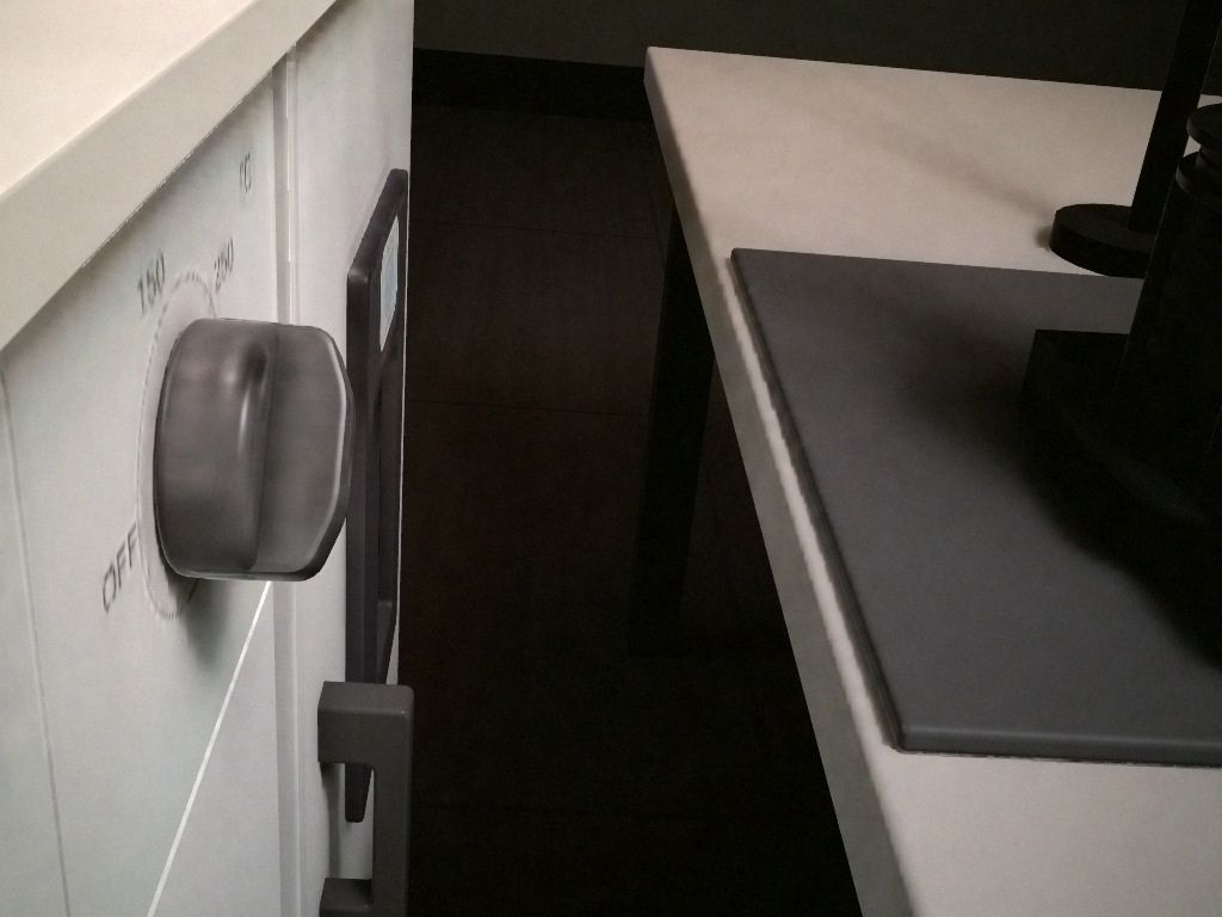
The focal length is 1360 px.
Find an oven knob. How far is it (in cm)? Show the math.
Pixel: (245, 423)
Opposite edges: (243, 579), (265, 321)
Apparent span = sqrt((265 - 243)**2 + (579 - 321)**2) = 259 px
Real span ~ 3.9 cm
Depth = focal length * real span / apparent span = 1360 * 3.9 / 259 = 20.5 cm
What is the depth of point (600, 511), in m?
1.214
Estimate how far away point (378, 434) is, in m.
0.426
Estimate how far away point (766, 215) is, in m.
0.560
